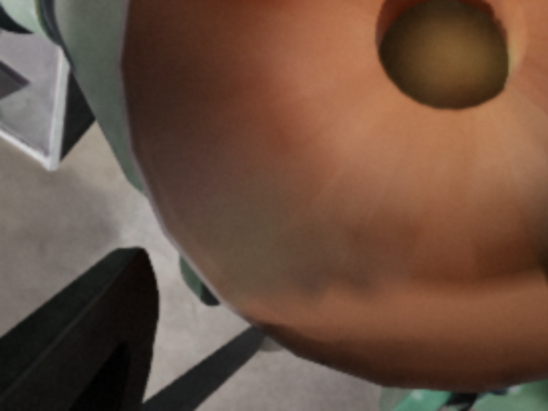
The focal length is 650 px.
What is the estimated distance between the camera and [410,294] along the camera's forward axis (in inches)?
3.19

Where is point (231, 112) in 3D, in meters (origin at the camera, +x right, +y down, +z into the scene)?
(-0.005, -0.012, 0.086)

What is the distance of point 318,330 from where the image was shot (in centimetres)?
8.3

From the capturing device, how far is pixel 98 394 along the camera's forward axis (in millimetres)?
104

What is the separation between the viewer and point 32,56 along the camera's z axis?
0.301 metres

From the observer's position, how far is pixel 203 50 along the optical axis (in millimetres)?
87

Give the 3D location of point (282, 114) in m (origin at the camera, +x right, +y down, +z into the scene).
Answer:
(0.001, -0.012, 0.085)

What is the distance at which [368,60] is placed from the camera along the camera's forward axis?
0.272 feet

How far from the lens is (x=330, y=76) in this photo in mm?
84

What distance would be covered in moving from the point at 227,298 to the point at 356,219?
20 millimetres

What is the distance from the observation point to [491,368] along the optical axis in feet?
0.260

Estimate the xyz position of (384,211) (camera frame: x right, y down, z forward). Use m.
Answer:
(0.014, 0.001, 0.082)

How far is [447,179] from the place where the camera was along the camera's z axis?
81mm
